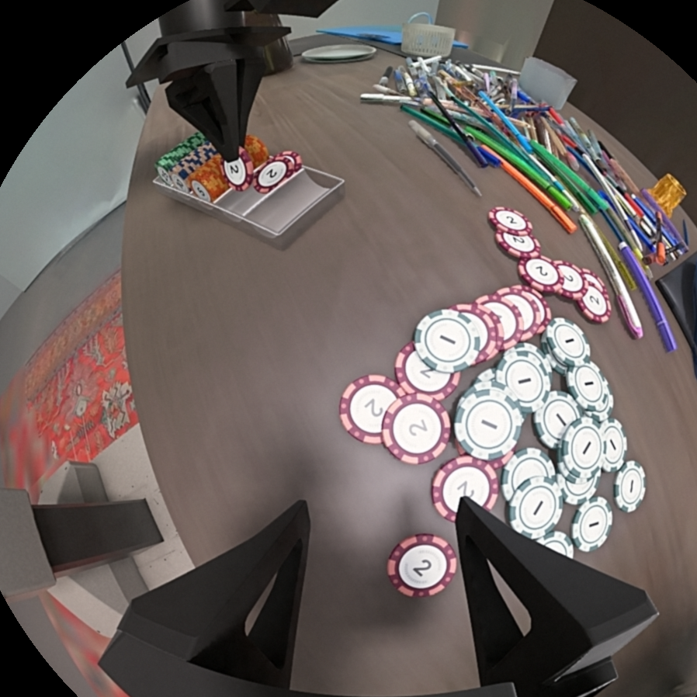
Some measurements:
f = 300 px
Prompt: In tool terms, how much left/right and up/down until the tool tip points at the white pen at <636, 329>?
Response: 22.2 centimetres right, 6.0 centimetres up

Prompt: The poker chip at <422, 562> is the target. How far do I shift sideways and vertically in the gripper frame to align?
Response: 2.2 centimetres right, 6.1 centimetres down

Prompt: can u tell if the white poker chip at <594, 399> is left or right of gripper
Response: Right

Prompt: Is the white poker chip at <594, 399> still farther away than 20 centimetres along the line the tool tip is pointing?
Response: Nope

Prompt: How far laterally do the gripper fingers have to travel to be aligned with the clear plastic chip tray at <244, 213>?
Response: 10.2 centimetres left

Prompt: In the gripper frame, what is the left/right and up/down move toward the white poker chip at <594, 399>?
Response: 14.6 centimetres right, 1.3 centimetres up

